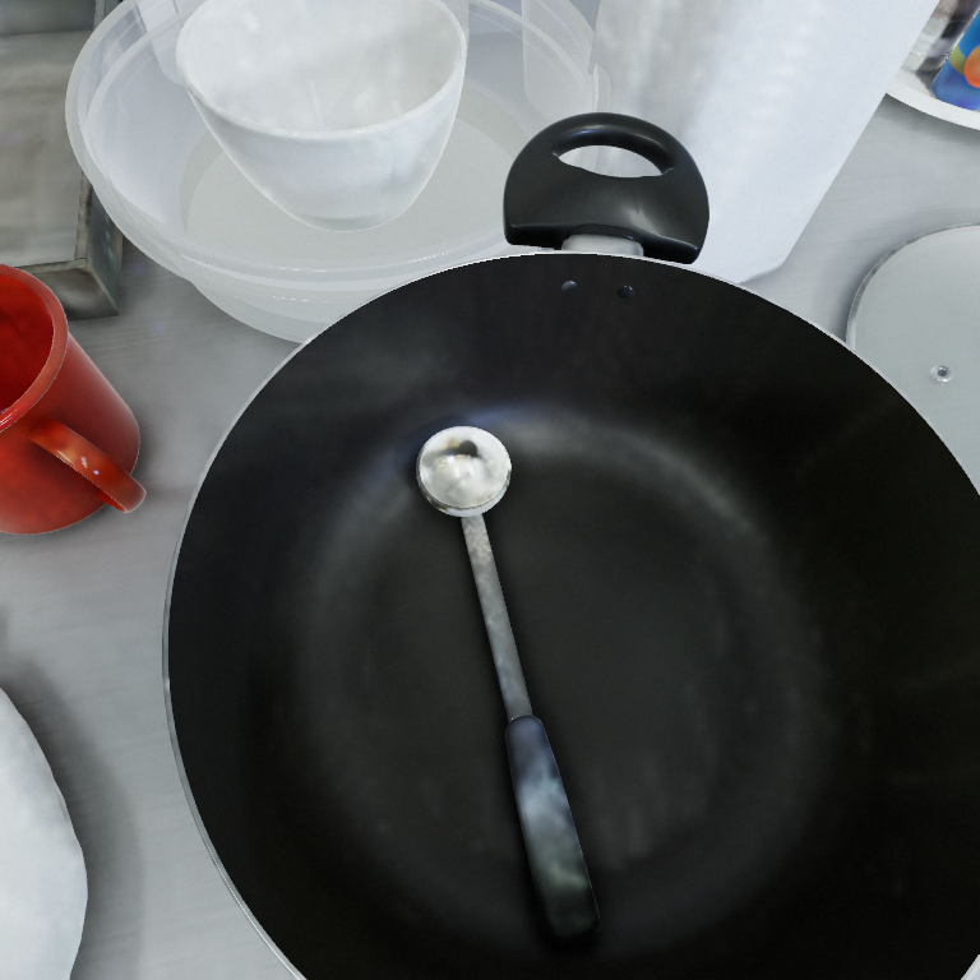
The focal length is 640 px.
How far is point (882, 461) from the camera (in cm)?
23.2
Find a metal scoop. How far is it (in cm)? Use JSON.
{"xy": [569, 909], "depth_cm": 22.1}
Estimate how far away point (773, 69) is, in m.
0.26
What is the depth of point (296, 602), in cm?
26.5
